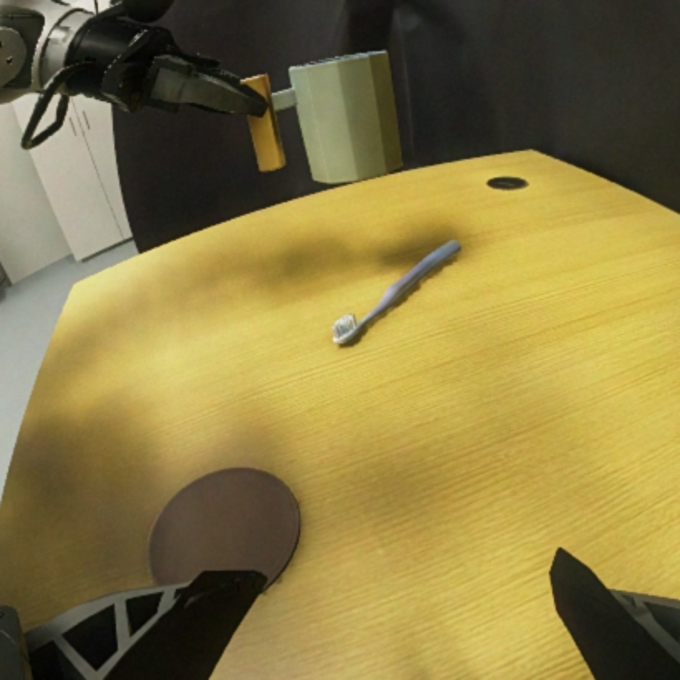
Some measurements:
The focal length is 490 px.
The distance from the camera to the pale blue toothbrush seen at (x=340, y=334) is 39.1 centimeters.
The camera's distance to point (x=584, y=473) is greater than its distance to point (x=405, y=594) by 3.3 centimeters.
From the lens, point (x=375, y=272) is about 48.7 centimeters away.
